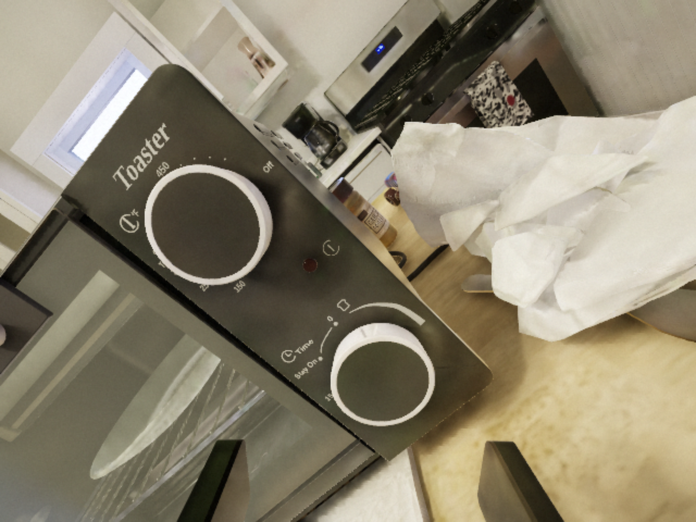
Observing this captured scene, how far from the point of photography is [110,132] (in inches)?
4.57

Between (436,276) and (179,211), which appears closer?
(179,211)

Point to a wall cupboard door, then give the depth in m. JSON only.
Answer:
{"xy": [187, 63], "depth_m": 1.196}

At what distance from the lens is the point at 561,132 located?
21.1cm

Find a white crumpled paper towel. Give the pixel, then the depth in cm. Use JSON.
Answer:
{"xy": [605, 204], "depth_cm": 13.3}

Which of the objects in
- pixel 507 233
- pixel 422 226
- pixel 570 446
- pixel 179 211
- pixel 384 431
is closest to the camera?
pixel 179 211

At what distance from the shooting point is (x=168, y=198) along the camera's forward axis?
0.105 meters

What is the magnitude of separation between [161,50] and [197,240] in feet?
5.922

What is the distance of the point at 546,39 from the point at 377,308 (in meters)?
1.649

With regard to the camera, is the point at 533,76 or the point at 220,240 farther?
the point at 533,76

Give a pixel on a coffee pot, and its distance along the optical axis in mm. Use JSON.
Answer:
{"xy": [321, 143], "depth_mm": 1609}

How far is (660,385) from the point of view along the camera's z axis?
4.70 inches

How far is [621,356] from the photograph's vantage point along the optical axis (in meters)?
0.135

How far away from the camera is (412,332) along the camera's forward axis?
0.455ft

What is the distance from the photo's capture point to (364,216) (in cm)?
38.4

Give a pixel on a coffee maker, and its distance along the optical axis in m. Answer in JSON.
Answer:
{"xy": [301, 120], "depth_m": 1.566}

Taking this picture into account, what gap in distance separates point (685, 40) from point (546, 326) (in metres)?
1.536

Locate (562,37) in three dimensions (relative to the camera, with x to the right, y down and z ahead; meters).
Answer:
(0.928, -0.965, 1.350)

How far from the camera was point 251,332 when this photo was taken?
0.453 feet

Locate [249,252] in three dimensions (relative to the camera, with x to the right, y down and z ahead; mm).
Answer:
(-35, -3, 111)

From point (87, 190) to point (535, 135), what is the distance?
10.08 inches
